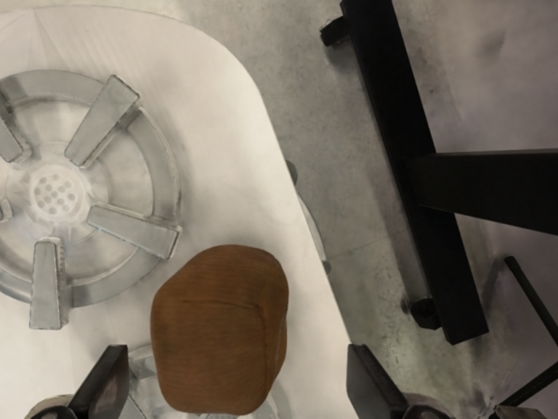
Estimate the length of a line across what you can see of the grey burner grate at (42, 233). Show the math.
Physical span ~ 13.6 cm
Edges: (38, 329), (50, 70)
Span in the image = sqrt((50 - 38)**2 + (329 - 70)**2) = 259 px
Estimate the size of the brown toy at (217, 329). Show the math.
Physical span ~ 7.4 cm
Edges: (214, 414), (222, 244)
Span in the image = sqrt((222 - 214)**2 + (414 - 244)**2) = 170 px
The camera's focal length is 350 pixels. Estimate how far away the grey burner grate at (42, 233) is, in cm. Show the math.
Distance = focal length * physical span / span in the image = 350 * 13.6 / 259 = 18.4 cm
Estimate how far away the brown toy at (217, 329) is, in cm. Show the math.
Distance = focal length * physical span / span in the image = 350 * 7.4 / 170 = 15.2 cm
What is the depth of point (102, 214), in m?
0.18
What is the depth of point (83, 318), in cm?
21.1
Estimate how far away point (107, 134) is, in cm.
17.1
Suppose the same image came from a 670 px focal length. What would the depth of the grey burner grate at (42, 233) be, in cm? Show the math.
Distance = focal length * physical span / span in the image = 670 * 13.6 / 259 = 35.2 cm
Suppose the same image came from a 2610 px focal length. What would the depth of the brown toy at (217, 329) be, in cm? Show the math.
Distance = focal length * physical span / span in the image = 2610 * 7.4 / 170 = 113.6 cm
